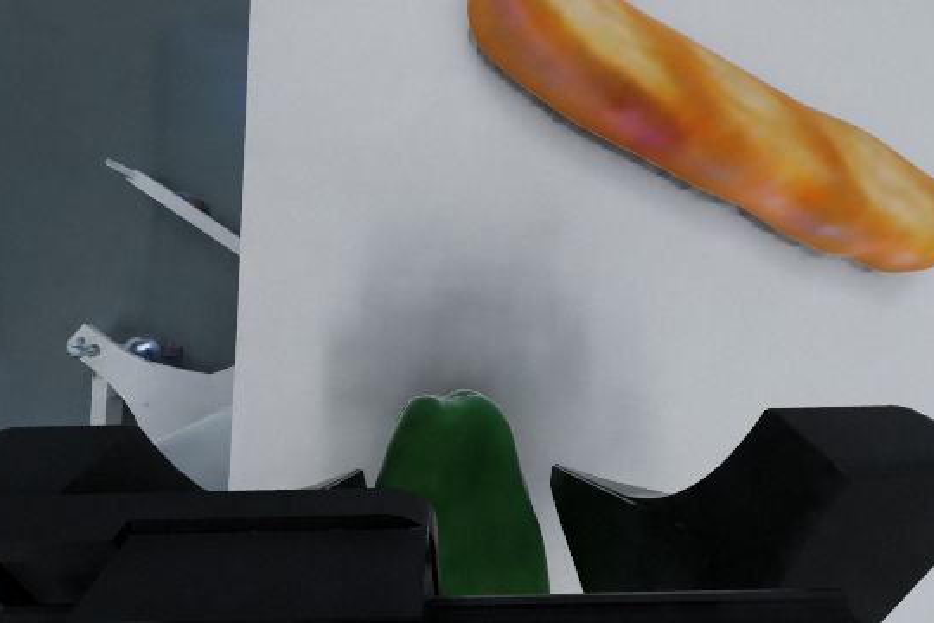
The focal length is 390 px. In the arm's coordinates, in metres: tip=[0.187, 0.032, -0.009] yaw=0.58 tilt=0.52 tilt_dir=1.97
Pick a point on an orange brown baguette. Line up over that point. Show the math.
Orange brown baguette: at (620, 66)
Where the gripper would land: (450, 448)
Gap right in the image ≈ 0.076 m
Gap up in the image ≈ 0.171 m
Image right, in the arm's axes = (cos(yaw), sin(yaw)) = (cos(0.58), sin(0.58)) = (0.836, 0.548)
Image up, in the arm's axes = (-sin(yaw), cos(yaw)) = (-0.548, 0.836)
Move = gap right × image right + gap up × image up = 0.076 × (0.836, 0.548) + 0.171 × (-0.548, 0.836) = (-0.030, 0.185) m
New position = tip + move = (0.187, 0.032) + (-0.030, 0.185) = (0.157, 0.217) m
Distance to move = √((-0.030)² + 0.185²) = 0.187 m
Lined up already (within 0.02 m)? 0.187 ≥ 0.02, so no
